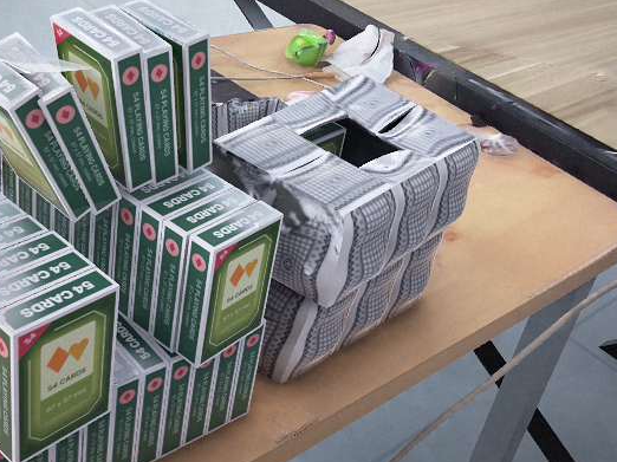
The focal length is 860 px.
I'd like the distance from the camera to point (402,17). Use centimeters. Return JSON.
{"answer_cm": 130.8}
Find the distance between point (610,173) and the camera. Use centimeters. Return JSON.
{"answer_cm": 100.8}
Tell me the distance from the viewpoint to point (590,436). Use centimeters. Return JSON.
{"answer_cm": 174.3}
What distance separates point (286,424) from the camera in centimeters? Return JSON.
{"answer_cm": 62.1}
